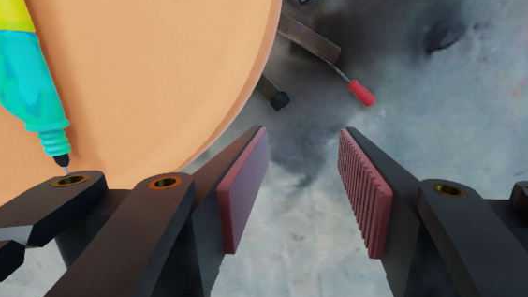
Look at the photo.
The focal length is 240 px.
Camera frame vertical offset sign from the gripper axis for pixel x=162, y=17 ... up
pixel x=162, y=17 offset left or right of the jaws ... 2.6in left
hand-frame displacement to pixel x=172, y=15 ... 2.4in left, 2.5in up and 0.2in forward
TCP to pixel x=162, y=17 along tool axis ... 0.2in
